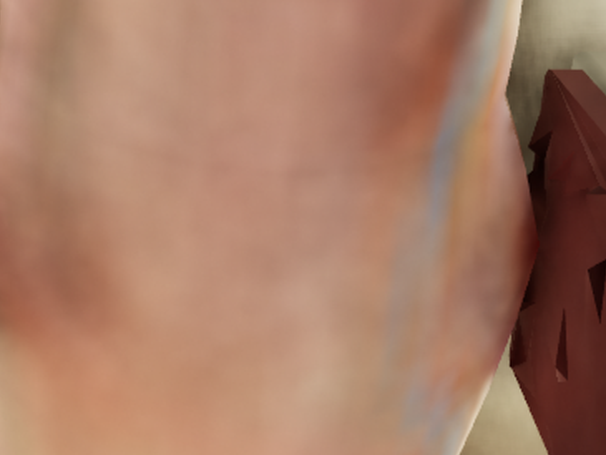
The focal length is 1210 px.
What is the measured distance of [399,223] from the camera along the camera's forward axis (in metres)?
0.064

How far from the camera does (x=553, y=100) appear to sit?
74 mm

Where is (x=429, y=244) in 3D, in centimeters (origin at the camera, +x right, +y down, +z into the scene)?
(0.7, 0.1, 6.5)

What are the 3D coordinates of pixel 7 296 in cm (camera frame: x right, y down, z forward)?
(-1.7, 0.4, 6.7)

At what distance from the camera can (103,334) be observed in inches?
2.53

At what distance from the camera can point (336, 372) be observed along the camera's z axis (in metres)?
0.064

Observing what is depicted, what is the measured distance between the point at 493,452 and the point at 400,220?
0.045 m

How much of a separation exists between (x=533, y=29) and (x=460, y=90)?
0.019 m

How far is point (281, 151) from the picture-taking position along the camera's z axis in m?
0.061

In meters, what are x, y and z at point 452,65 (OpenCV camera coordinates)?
(0.007, -0.008, 0.061)

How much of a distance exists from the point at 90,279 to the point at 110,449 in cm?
1.1

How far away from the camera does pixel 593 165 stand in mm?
66

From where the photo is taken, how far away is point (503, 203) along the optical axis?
6.8cm

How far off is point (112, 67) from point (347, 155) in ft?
0.042

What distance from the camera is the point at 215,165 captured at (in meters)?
0.061

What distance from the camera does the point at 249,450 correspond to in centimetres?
6.6

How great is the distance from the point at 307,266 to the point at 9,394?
0.072ft

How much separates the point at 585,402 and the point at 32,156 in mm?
33
